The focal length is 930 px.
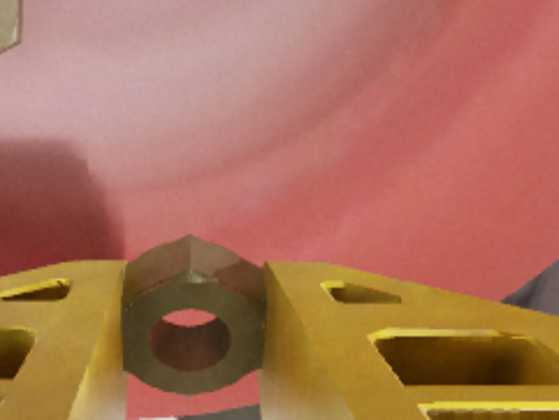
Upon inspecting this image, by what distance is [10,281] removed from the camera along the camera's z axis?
0.073 metres

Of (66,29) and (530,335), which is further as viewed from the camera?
(66,29)

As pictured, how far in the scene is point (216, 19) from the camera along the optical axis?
0.167 meters

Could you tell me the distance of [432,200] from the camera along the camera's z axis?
0.505 ft

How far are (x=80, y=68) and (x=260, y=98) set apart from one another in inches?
1.36

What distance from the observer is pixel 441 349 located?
0.066m

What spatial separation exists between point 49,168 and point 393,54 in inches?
2.44

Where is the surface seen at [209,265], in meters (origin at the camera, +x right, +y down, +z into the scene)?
(-0.006, 0.005, 0.080)

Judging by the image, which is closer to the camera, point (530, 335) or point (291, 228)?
point (530, 335)

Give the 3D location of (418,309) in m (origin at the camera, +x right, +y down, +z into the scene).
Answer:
(0.010, 0.007, 0.070)

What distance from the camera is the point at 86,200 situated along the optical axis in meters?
0.159

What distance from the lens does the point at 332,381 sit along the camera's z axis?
55 millimetres

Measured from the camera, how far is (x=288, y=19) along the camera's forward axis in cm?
16.5

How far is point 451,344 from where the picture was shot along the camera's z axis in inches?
2.60

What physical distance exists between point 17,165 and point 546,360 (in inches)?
4.71

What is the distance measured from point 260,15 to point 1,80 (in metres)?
0.049
